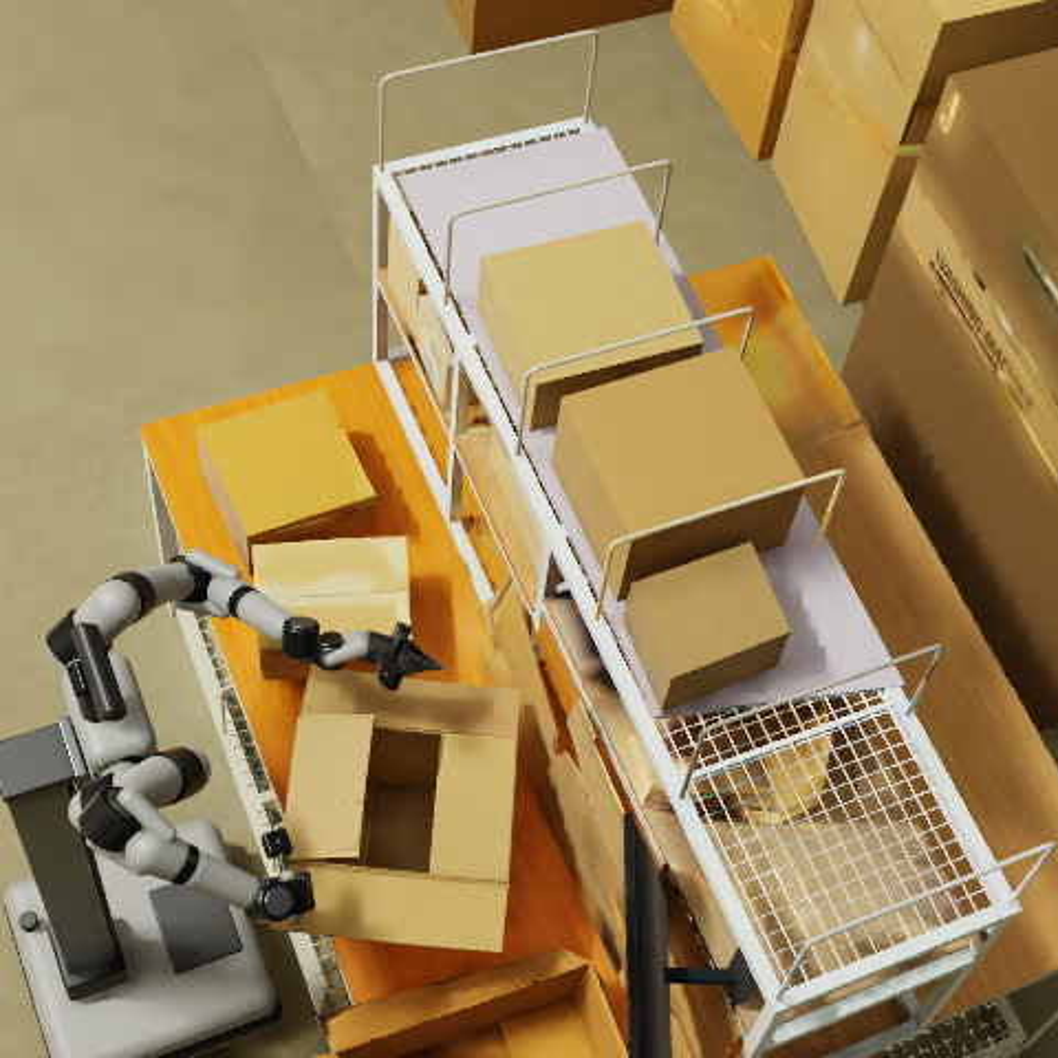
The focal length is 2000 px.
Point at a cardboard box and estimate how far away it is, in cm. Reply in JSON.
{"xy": [318, 470], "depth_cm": 407.5}
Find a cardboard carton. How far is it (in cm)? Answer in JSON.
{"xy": [724, 620], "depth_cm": 332.4}
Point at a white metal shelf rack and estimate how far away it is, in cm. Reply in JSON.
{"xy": [827, 904], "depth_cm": 345.8}
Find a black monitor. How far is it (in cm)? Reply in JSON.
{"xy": [644, 1026], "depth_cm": 309.9}
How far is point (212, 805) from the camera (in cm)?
471.0
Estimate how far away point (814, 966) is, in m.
3.40
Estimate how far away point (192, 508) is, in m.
4.17
